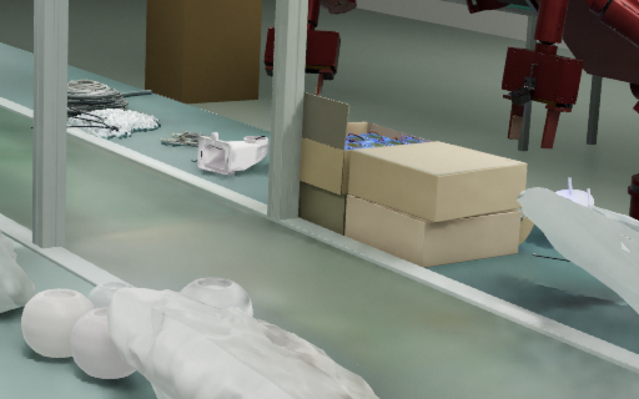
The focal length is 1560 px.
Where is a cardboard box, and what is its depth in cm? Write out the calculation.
Location: (381, 231)
Edge pixels: (345, 227), (521, 243)
Size in pixels = sqrt((521 - 345)^2 + (243 - 227)^2) = 177 px
Physical size ≈ 29.1 cm
Depth = focal length * physical size / size in pixels = 1560 * 29.1 / 177 = 256.5 cm
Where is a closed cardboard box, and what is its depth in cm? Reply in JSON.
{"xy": [448, 175], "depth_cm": 241.5}
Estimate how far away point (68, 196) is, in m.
2.807
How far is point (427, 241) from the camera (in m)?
2.432
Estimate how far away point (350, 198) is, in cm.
258.3
